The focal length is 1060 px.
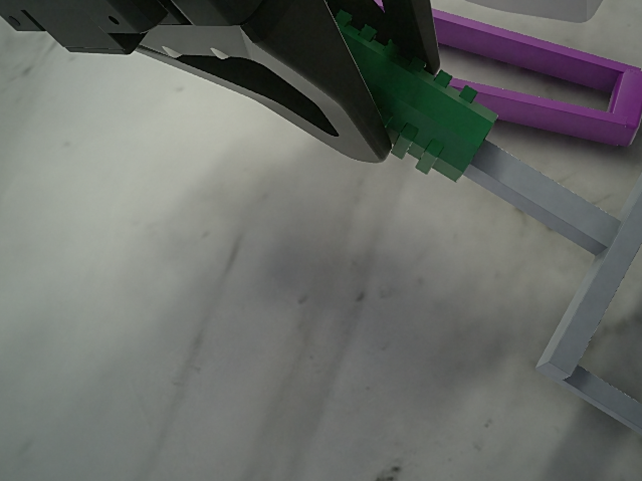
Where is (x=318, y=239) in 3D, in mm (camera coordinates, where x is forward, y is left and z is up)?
(335, 1, 0)

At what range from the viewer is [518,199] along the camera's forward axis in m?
0.293

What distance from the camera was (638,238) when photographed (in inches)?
11.32

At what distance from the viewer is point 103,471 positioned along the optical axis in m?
0.310

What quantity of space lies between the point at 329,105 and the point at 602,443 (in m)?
0.128

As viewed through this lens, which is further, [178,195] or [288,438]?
[178,195]

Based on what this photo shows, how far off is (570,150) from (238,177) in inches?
4.21

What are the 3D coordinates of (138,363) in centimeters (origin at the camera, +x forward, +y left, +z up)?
(32.2, 5.5, -3.7)

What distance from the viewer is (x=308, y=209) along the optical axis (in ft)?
1.111

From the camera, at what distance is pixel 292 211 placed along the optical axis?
0.339m

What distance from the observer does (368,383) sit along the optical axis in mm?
316

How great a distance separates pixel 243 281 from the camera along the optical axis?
1.084ft

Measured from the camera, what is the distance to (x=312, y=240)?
33.4cm

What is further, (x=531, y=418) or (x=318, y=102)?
(x=531, y=418)

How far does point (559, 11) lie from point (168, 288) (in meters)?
0.177

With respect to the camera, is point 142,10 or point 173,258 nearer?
point 142,10

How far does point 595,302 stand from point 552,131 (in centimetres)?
8.1
